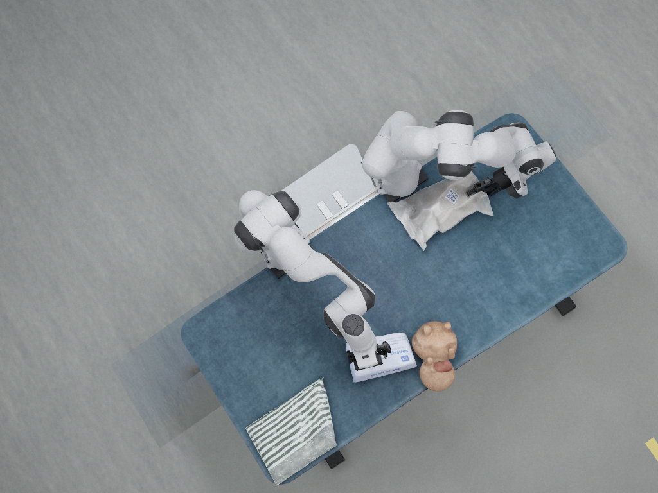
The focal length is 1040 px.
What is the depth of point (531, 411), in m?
4.273
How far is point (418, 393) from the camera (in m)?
3.635
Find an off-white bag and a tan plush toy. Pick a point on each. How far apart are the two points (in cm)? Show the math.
Off-white bag: pixel (430, 207), depth ≈ 375.5 cm
Tan plush toy: pixel (433, 339), depth ≈ 355.4 cm
Offset across the image ≈ 46.1 cm
Depth offset = 375.5 - 355.4 = 20.1 cm
Total distance = √(offset across the image² + depth offset²) = √(46.1² + 20.1²) = 50.3 cm
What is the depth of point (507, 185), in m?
3.673
